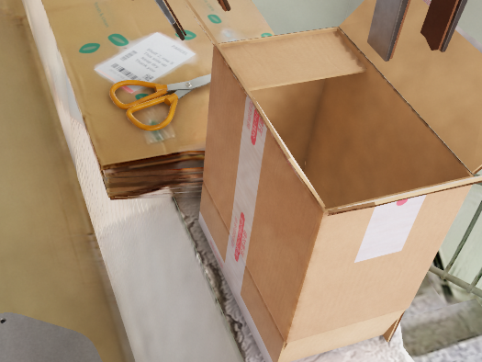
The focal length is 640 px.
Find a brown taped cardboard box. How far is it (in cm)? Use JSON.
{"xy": [368, 173], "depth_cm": 67.2}
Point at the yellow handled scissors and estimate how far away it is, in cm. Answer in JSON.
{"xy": [197, 81], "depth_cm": 88.9}
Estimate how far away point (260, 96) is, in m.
0.701
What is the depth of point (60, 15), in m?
0.998
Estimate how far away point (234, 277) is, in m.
0.729
